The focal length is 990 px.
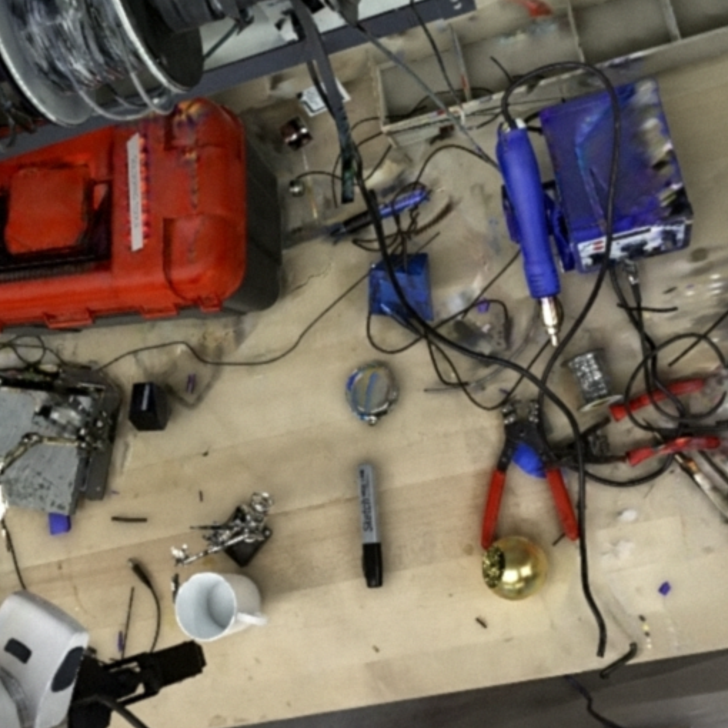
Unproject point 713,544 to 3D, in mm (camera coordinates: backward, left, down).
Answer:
(-1048, -367, 190)

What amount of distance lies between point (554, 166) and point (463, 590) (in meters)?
0.473

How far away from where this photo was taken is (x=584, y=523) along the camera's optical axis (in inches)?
42.32

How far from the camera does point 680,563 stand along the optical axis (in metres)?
1.054

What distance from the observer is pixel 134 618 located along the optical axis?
3.979 feet

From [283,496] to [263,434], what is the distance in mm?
79

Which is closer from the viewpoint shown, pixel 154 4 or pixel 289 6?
pixel 154 4

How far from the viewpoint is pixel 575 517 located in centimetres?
109.1

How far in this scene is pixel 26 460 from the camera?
49.76 inches

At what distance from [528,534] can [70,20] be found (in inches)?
27.39

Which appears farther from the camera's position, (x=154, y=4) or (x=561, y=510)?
(x=561, y=510)

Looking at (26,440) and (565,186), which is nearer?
(565,186)

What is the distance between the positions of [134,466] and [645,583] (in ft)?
2.046

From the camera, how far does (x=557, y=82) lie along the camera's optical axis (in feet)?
3.699

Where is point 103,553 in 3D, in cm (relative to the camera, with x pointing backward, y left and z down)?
(-123.9, 32.2, 23.4)

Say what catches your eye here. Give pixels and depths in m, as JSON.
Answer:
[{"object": "parts tray", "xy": [643, 19], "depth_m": 1.160}, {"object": "red handled pliers", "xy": [520, 434], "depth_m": 1.109}, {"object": "white mug", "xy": [213, 597], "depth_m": 1.176}]

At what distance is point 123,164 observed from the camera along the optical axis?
1.059 metres

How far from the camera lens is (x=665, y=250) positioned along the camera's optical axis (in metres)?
1.096
